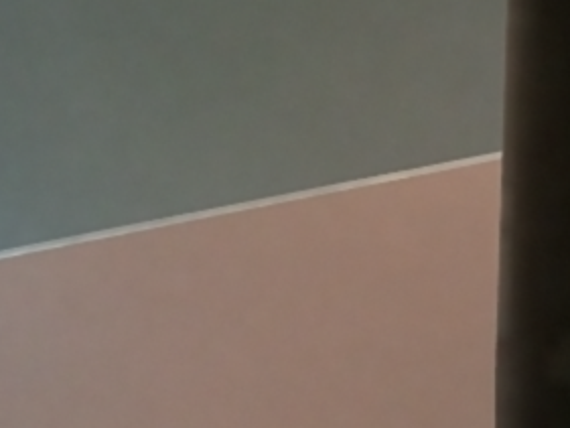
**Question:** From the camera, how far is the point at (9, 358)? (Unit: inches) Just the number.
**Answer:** 26.5

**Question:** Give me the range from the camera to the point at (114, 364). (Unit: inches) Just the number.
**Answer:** 26.4

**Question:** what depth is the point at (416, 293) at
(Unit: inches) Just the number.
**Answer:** 27.5

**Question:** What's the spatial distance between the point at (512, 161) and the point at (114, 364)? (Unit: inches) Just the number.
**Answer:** 10.0

